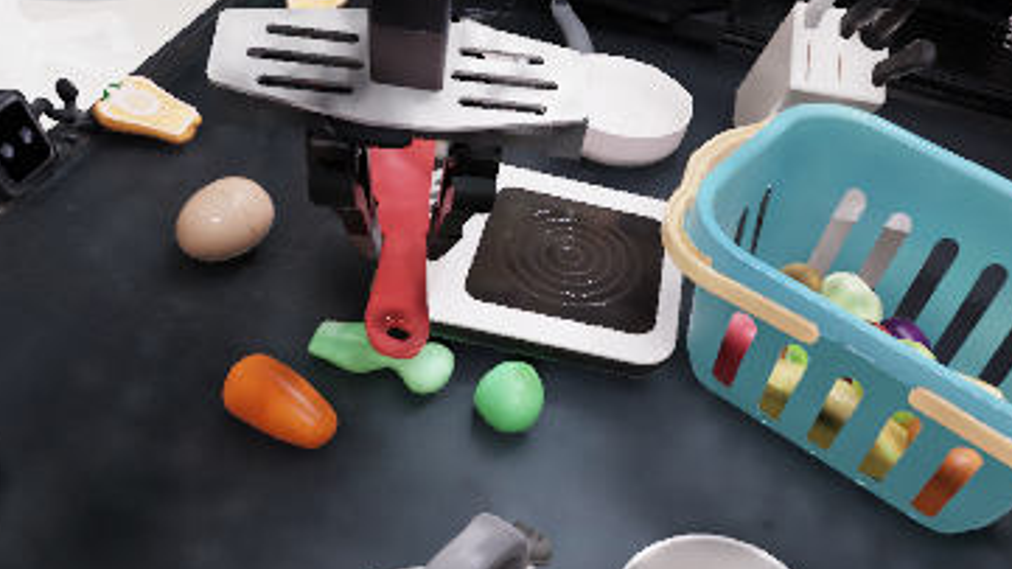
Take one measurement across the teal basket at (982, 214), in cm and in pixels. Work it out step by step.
Real size ≈ 19.1 cm
Edge pixels: (858, 484), (1009, 182)
Apparent size = √((1009 - 858)² + (484 - 182)²) = 338 px
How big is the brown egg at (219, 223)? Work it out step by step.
Real size ≈ 5.7 cm
Edge pixels: (189, 254), (259, 184)
Apparent size = √((259 - 189)² + (254 - 184)²) = 99 px
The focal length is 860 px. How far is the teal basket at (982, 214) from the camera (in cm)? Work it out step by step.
Distance from the camera = focal length · real size / apparent size = 860 · 19.1 / 338 = 48.6 cm
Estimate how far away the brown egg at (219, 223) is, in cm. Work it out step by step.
Distance from the camera = focal length · real size / apparent size = 860 · 5.7 / 99 = 49.5 cm
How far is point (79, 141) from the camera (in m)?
0.574
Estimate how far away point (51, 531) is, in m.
0.393
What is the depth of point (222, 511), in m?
0.414
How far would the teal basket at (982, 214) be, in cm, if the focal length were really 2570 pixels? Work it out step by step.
Distance from the camera = focal length · real size / apparent size = 2570 · 19.1 / 338 = 145.2 cm
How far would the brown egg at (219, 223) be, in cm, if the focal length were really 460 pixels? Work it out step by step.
Distance from the camera = focal length · real size / apparent size = 460 · 5.7 / 99 = 26.5 cm
